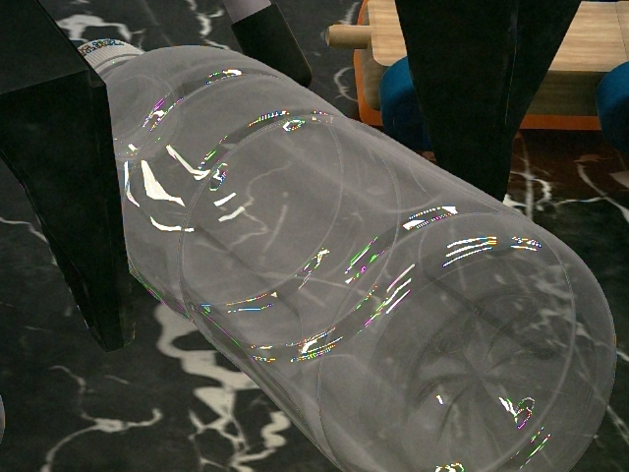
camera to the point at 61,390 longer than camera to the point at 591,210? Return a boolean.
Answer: False
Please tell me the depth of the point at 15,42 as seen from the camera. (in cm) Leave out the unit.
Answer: 37.4
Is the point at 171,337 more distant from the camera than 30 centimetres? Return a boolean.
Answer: True
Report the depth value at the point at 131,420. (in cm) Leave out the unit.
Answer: 43.6
